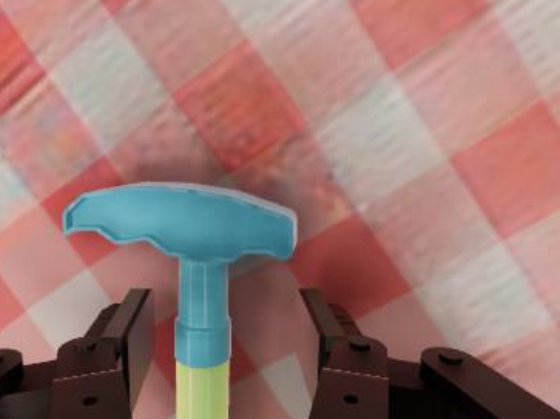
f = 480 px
Would you say the spot at pixel <425, 367> or the spot at pixel <79, 213> is farther from the camera? -> The spot at pixel <79, 213>
I wonder if the spot at pixel <118, 375> is further away from the camera than the spot at pixel <204, 401>. Reply YES or NO. -> NO
What is the true 3D distance from the spot at pixel <118, 375> to the spot at pixel <204, 401>? [centimeters] Say it as you would aloud. -> Seven centimetres
Please tell me the depth of the spot at pixel <80, 216> as seen from the camera. [centimeters] Say it as you would aloud. -> Fifteen centimetres
depth from camera for the spot at pixel <210, 407>
[centimeters] Say it as you would aloud. -> Fifteen centimetres
What's the distance from my viewpoint to the spot at pixel <267, 239>? [centimeters] Say it as you would aloud. -> Fifteen centimetres
Between the spot at pixel <267, 239> and the spot at pixel <79, 213>, how far is it? [centimeters] Say it as you would aloud. -> Six centimetres
